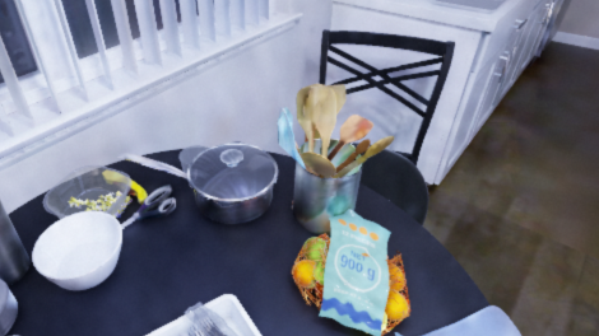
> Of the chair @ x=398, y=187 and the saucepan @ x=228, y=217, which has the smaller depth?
the saucepan
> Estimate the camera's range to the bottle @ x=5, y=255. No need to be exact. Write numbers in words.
sixty-eight centimetres
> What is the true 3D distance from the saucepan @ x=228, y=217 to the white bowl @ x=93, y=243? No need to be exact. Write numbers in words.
twenty-nine centimetres
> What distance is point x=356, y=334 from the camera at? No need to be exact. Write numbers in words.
seventy-two centimetres
